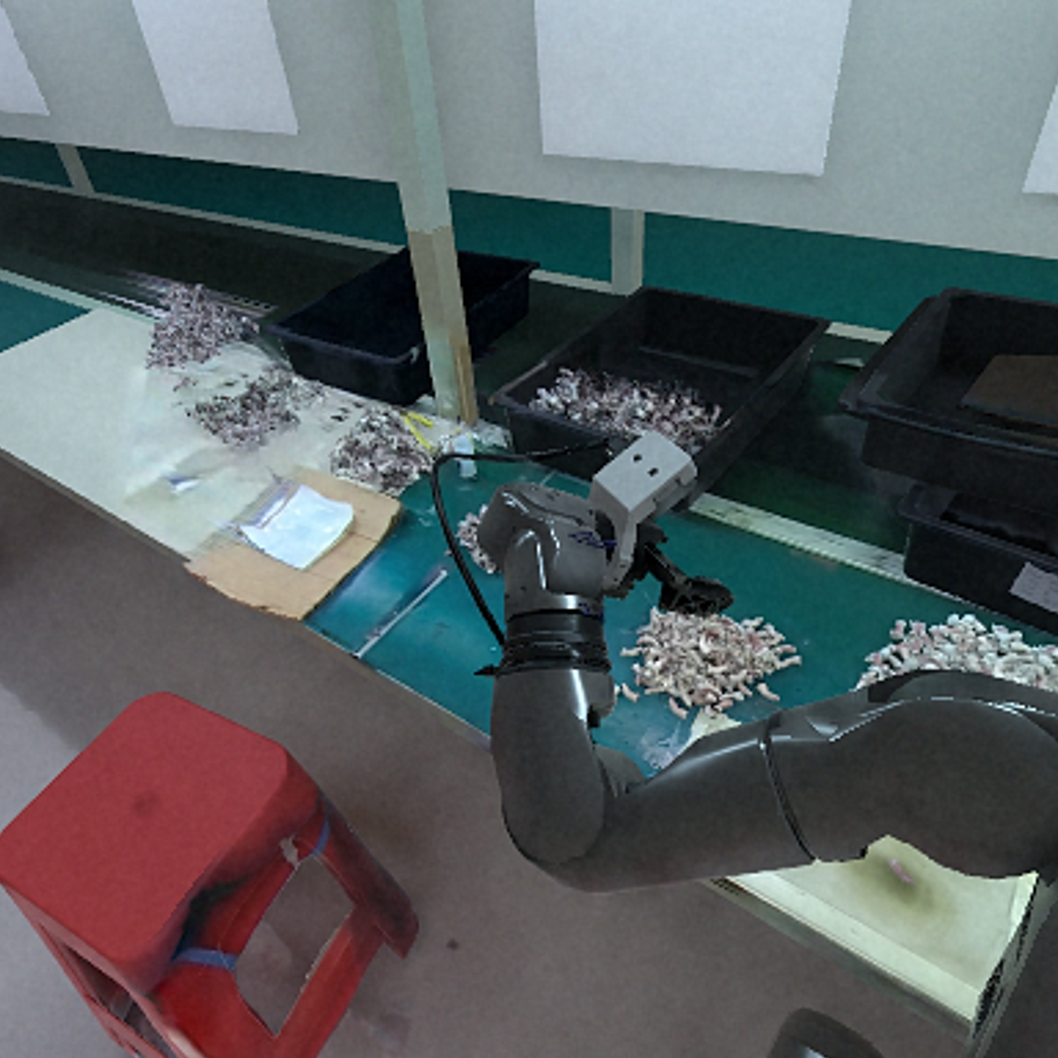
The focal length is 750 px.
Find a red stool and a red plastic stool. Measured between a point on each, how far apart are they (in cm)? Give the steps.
Red stool: at (128, 819), depth ~ 90.7 cm
Red plastic stool: at (359, 962), depth ~ 114.0 cm
Gap across the image ~ 39.3 cm
Depth gap = 114.0 - 90.7 = 23.3 cm
Distance = sqrt(gap across the image**2 + depth gap**2) = sqrt(39.3**2 + 23.3**2) = 45.7 cm
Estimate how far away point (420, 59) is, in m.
0.83
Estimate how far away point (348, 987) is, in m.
1.12
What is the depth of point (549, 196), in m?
0.85
